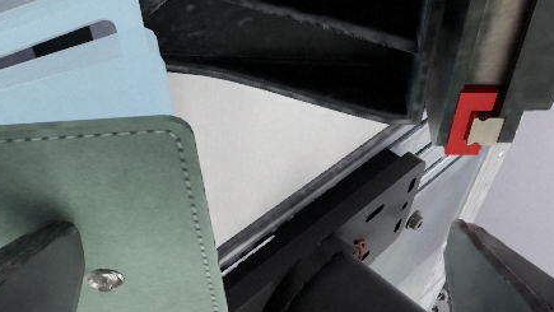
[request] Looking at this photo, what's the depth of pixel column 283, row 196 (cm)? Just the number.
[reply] 35.1
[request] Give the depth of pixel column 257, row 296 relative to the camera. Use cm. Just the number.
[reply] 33.9
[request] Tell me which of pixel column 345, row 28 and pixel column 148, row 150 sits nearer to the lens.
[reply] pixel column 148, row 150
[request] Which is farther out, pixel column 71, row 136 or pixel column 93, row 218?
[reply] pixel column 93, row 218
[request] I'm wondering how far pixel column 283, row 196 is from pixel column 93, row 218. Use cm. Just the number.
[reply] 20.7
